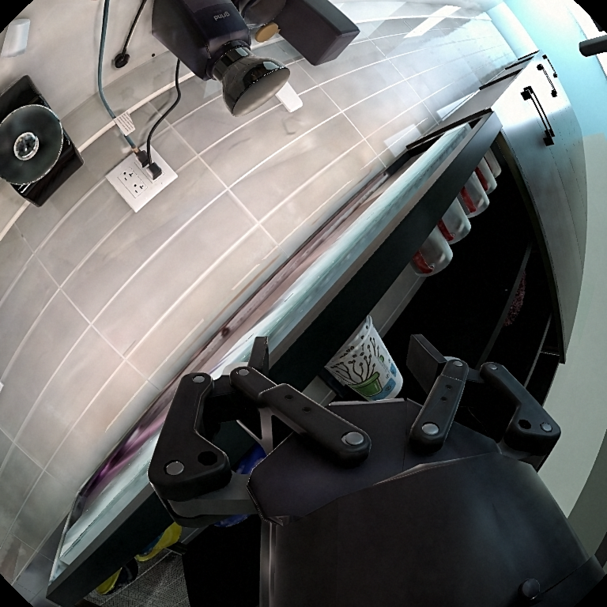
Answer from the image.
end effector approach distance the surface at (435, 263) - 26.7 centimetres
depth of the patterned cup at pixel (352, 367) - 31.4 centimetres
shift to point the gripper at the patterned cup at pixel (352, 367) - Right 4.0 centimetres, down 9.2 centimetres
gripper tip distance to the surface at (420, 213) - 24.5 centimetres
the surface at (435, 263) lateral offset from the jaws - Right 21.4 centimetres
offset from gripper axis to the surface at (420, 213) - Right 13.8 centimetres, up 8.5 centimetres
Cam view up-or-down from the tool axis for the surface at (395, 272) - Up
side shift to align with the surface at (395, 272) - Right 9.2 centimetres
